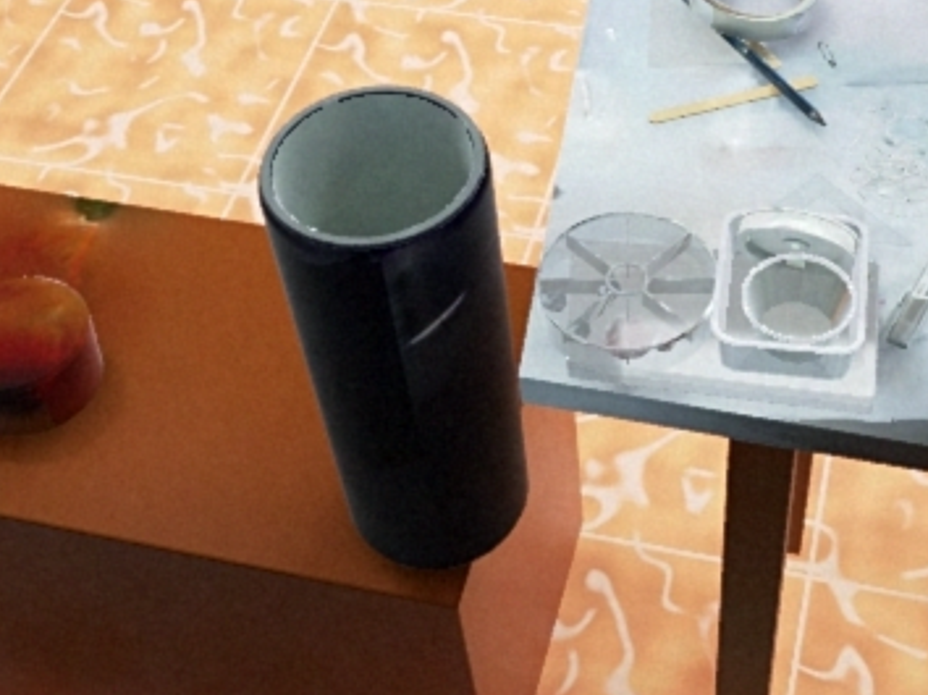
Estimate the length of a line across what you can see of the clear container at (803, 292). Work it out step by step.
Physical span ≈ 6.0 cm
Opposite edges: (742, 300), (857, 300)
Span in pixels = 857 - 742 = 115 px
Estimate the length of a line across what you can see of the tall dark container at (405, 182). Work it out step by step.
Physical span ≈ 13.7 cm
Opposite edges: (304, 356), (508, 297)
Span in pixels = √((508 - 304)² + (356 - 297)²) = 212 px
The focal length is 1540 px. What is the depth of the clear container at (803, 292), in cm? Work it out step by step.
Depth = focal length · physical span / span in pixels = 1540 · 6.0 / 115 = 80.3 cm
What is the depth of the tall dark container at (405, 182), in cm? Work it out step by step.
Depth = focal length · physical span / span in pixels = 1540 · 13.7 / 212 = 99.5 cm
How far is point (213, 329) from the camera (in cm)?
131.8
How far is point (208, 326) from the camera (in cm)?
132.0
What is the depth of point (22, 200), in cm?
143.3
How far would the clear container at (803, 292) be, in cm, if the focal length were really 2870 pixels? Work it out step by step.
Depth = focal length · physical span / span in pixels = 2870 · 6.0 / 115 = 149.7 cm
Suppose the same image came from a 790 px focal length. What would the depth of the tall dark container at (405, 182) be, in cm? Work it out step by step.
Depth = focal length · physical span / span in pixels = 790 · 13.7 / 212 = 51.1 cm
